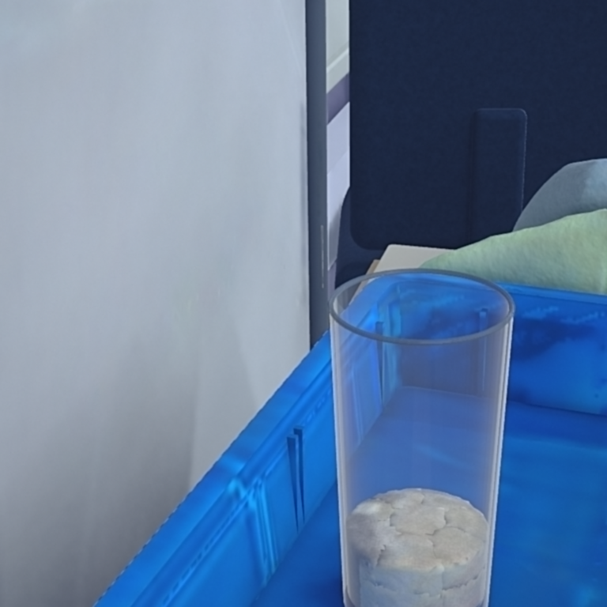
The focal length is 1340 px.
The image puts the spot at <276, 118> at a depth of 1.14 m.
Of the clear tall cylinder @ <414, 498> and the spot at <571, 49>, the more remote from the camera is the spot at <571, 49>.
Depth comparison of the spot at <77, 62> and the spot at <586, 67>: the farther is the spot at <586, 67>.
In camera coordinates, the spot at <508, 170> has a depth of 1.51 m.
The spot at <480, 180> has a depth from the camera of 1.52 m.
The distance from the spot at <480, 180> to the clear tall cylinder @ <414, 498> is 1.07 m.
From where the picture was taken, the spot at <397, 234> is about 1.57 m away.
